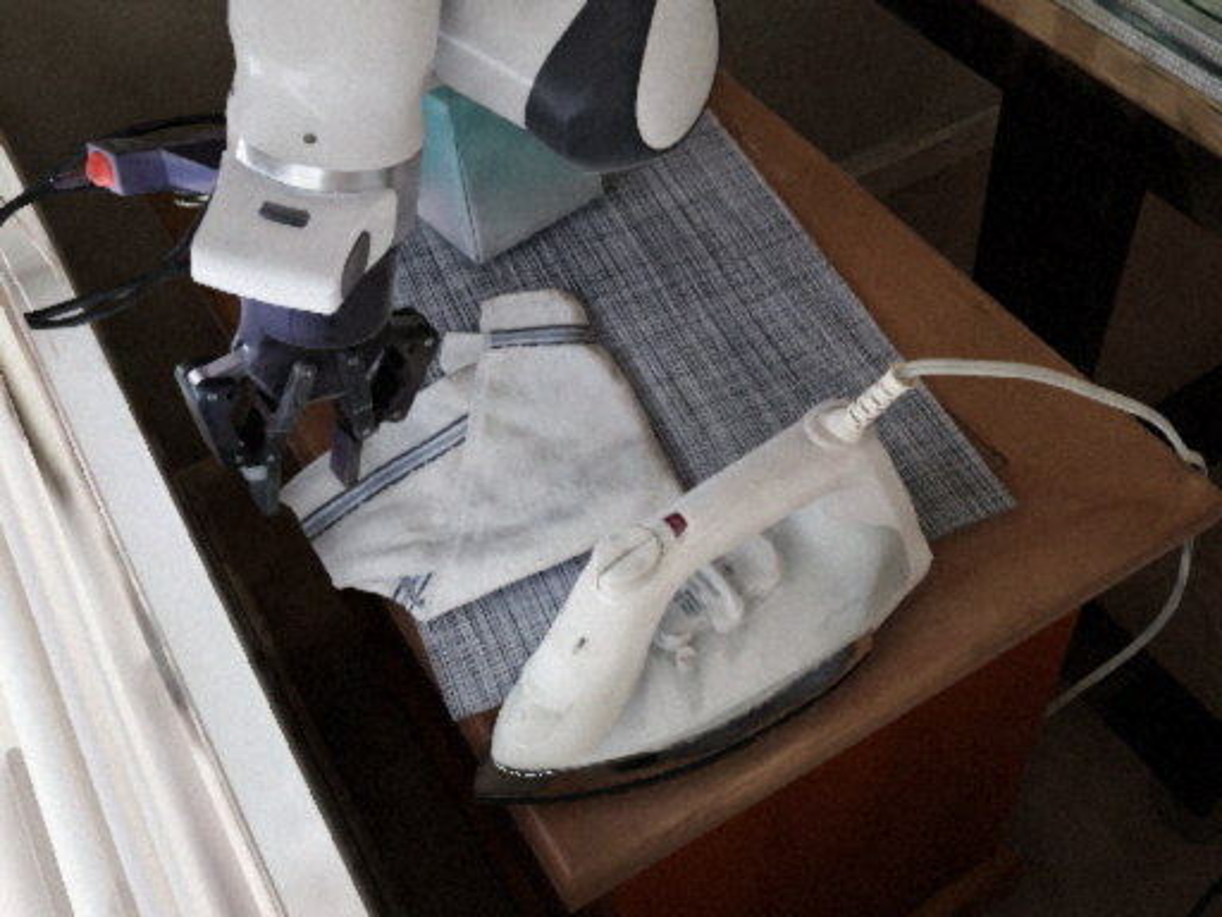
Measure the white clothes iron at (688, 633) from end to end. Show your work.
Actual size ≈ 23.7 cm
Opposite edges: (482, 760), (909, 498)
Size in the image = √((909 - 482)² + (760 - 498)²) = 501 px
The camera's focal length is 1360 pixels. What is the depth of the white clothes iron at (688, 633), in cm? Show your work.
Depth = focal length × actual size / size in the image = 1360 × 23.7 / 501 = 64.3 cm
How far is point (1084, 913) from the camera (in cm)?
121.6
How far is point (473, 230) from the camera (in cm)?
88.2
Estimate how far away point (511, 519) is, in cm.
76.1
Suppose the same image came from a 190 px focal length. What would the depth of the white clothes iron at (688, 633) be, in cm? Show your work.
Depth = focal length × actual size / size in the image = 190 × 23.7 / 501 = 9.0 cm
